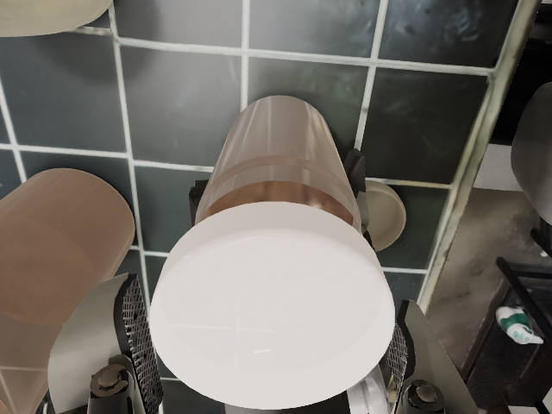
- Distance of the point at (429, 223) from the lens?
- 15 inches or so.
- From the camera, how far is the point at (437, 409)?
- About 4 inches.
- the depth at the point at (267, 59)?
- Looks like 12 inches.
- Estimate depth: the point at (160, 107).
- Approximately 12 inches.
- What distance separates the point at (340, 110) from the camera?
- I'd estimate 12 inches.
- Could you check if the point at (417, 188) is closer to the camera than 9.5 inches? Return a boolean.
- False
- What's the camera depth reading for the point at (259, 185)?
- Its depth is about 8 inches.
